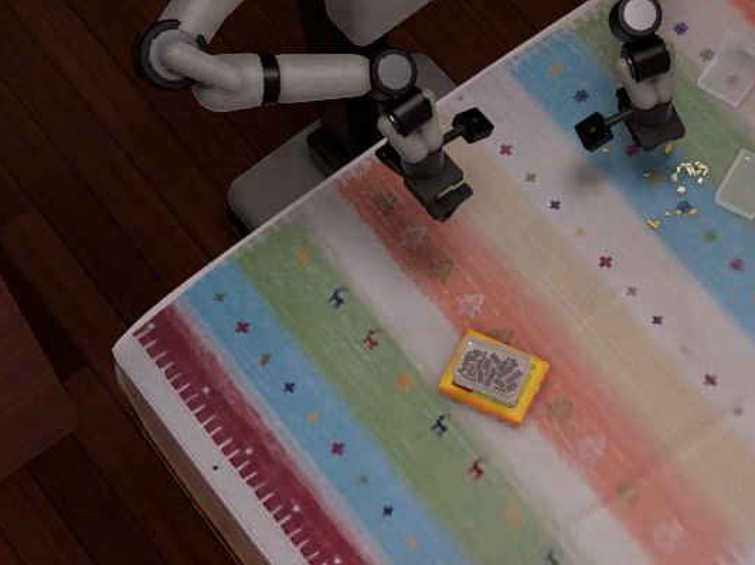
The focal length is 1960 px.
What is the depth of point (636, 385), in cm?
276.2
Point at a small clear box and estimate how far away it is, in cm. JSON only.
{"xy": [741, 54], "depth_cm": 294.8}
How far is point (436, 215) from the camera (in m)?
2.629
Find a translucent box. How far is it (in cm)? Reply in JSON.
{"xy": [751, 187], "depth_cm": 288.9}
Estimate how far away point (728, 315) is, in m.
2.804
